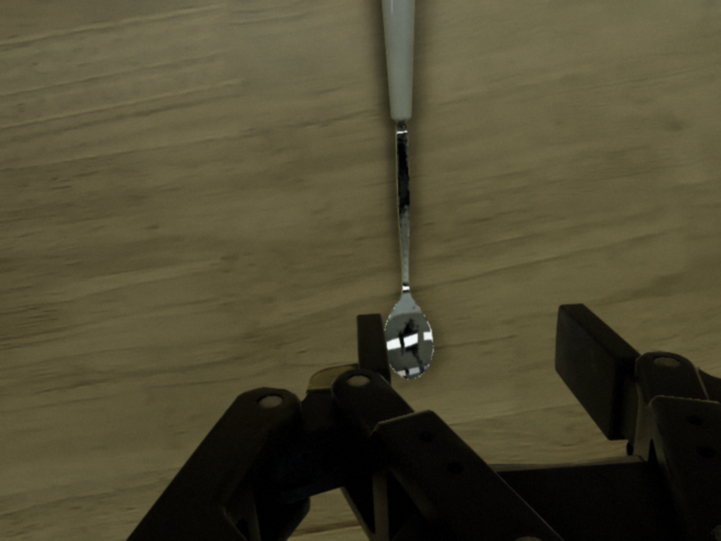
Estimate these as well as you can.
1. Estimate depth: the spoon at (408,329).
It's 26.9 cm away.
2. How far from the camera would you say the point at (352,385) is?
The camera is 12.0 cm from the point at (352,385).
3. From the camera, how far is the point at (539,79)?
24.5 cm from the camera.
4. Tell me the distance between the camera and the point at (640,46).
Close to 24.4 cm.
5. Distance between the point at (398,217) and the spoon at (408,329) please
Estimated: 5.4 cm.
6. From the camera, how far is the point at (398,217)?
I'd estimate 25.3 cm.
